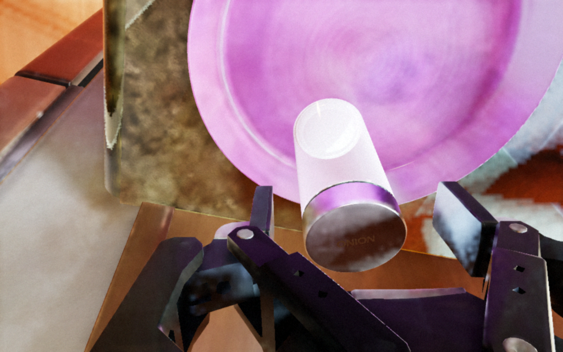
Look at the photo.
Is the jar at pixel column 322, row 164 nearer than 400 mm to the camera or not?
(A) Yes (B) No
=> (A) Yes
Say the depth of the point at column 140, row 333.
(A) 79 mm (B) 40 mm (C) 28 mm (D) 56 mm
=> (A) 79 mm
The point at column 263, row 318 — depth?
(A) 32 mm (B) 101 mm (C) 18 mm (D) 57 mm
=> (B) 101 mm
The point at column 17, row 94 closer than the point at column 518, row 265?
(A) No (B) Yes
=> (A) No
